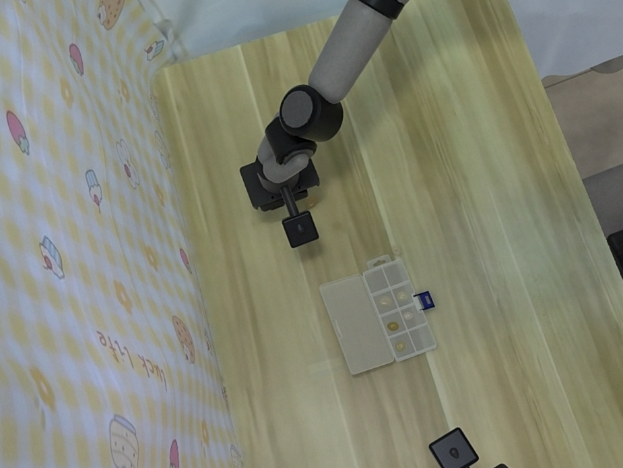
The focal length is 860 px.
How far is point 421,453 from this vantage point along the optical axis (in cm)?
120.4

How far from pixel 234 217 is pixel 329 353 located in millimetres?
259

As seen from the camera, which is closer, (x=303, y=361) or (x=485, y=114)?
(x=303, y=361)

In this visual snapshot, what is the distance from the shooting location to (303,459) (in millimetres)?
1216

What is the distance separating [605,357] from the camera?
4.006ft

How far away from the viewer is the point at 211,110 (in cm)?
139.4

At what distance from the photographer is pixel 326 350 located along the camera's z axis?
1.259m

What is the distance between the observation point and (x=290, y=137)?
3.606 ft

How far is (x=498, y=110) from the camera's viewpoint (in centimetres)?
134.8

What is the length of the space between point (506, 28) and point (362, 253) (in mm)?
439

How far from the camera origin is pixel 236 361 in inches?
49.86

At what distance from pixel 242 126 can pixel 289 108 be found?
1.082ft

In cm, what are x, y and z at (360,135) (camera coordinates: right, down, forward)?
(7.8, -15.6, 135.7)

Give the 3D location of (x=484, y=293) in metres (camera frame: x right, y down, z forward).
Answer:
(0.253, 0.087, 1.264)

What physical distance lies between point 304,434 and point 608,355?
1.457ft

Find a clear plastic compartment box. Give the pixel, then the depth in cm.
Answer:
(363, 294), 126.4 cm

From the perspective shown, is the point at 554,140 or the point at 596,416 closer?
the point at 596,416

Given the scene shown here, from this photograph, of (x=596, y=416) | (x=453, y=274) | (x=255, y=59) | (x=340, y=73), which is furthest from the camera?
(x=255, y=59)
